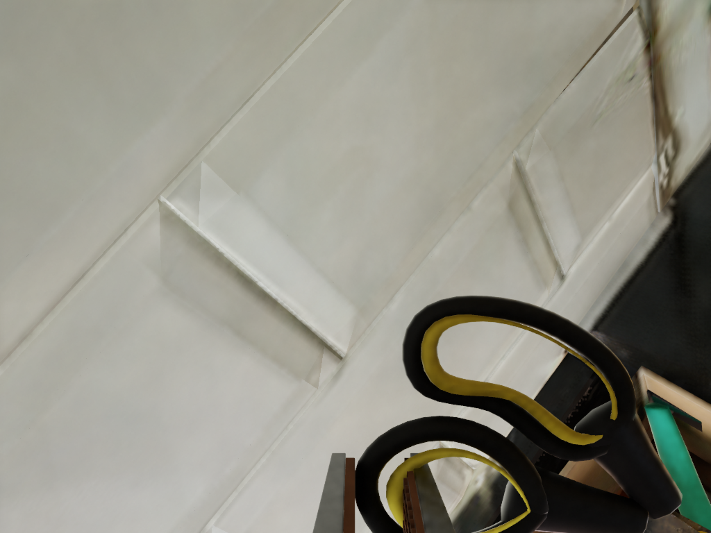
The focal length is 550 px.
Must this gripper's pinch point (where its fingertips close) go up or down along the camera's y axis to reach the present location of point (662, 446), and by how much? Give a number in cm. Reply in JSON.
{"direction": "down", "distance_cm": 2.6}

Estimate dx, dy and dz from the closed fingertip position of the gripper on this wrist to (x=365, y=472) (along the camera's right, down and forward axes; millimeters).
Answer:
(-4, -7, -5)

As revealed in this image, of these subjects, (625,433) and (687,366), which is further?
(687,366)

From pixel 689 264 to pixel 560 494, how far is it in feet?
0.680

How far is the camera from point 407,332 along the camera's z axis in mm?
169

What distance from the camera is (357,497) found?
0.173m

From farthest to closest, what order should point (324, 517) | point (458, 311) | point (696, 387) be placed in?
1. point (696, 387)
2. point (458, 311)
3. point (324, 517)

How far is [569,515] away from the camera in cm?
17.1

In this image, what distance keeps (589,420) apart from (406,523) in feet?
0.215

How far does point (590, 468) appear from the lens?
11.22 inches

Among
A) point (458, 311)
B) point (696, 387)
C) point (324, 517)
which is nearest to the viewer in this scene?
point (324, 517)

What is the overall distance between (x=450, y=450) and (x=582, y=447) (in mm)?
41

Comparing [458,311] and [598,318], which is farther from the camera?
[598,318]

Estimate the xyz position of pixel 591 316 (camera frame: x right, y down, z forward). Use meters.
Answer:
(0.141, 0.030, 0.329)

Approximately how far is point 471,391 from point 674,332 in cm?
19.5

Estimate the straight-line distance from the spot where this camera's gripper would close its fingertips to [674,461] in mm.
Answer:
203

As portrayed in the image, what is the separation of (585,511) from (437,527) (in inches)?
2.40

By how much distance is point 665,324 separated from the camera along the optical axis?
30.6 cm

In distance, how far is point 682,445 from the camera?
0.289 meters

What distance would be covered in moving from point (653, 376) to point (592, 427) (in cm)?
12.9

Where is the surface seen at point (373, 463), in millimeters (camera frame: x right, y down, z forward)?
(6, 61, 170)

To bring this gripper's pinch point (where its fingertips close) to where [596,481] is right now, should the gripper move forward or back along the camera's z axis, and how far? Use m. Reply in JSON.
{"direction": "forward", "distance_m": 0.125}

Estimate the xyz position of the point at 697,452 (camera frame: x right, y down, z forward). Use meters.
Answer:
(0.205, 0.111, 0.328)

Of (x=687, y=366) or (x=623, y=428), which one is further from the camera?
(x=687, y=366)

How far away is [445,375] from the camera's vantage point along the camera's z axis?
0.548 ft

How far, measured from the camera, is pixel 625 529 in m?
0.175

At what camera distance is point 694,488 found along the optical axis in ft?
0.949
